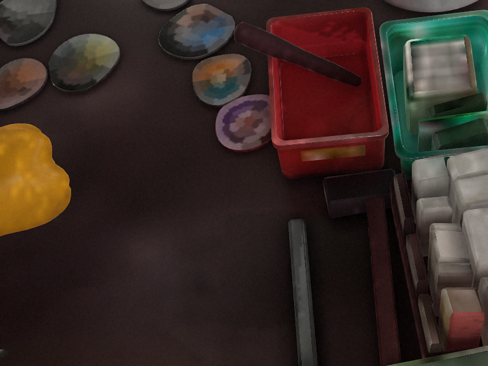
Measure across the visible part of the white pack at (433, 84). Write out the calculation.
Actual size ≈ 5.7 cm
Endpoints: (404, 87), (475, 80)
Size in pixels = √((475 - 404)² + (87 - 80)²) = 71 px
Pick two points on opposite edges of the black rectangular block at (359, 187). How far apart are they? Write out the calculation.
Actual size ≈ 3.3 cm
Endpoints: (358, 172), (363, 212)
Size in pixels = √((363 - 358)² + (212 - 172)²) = 40 px
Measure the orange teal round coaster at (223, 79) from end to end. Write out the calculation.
Actual size ≈ 5.7 cm
Endpoints: (192, 80), (250, 80)
Size in pixels = 250 - 192 = 58 px
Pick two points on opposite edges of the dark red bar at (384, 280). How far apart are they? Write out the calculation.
Actual size ≈ 1.5 cm
Endpoints: (373, 282), (392, 280)
Size in pixels = √((392 - 373)² + (282 - 280)²) = 19 px
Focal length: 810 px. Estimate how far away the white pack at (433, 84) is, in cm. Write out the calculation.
Distance from the camera = focal length · actual size / size in pixels = 810 · 5.7 / 71 = 65.0 cm
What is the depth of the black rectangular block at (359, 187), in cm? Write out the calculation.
Distance from the camera = focal length · actual size / size in pixels = 810 · 3.3 / 40 = 66.8 cm
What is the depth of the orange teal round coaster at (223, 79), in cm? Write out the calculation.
Distance from the camera = focal length · actual size / size in pixels = 810 · 5.7 / 58 = 79.6 cm
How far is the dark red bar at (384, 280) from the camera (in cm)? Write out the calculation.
Distance from the camera = focal length · actual size / size in pixels = 810 · 1.5 / 19 = 63.9 cm
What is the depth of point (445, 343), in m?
0.57
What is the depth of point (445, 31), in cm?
70.7
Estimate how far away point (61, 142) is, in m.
0.77
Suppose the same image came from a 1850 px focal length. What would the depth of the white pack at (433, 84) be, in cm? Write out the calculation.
Distance from the camera = focal length · actual size / size in pixels = 1850 · 5.7 / 71 = 148.5 cm
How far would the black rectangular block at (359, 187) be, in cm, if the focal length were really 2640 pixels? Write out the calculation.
Distance from the camera = focal length · actual size / size in pixels = 2640 · 3.3 / 40 = 217.8 cm
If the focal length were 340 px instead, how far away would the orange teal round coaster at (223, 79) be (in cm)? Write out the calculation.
Distance from the camera = focal length · actual size / size in pixels = 340 · 5.7 / 58 = 33.4 cm
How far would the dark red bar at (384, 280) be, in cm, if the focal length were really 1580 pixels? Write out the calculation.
Distance from the camera = focal length · actual size / size in pixels = 1580 · 1.5 / 19 = 124.7 cm
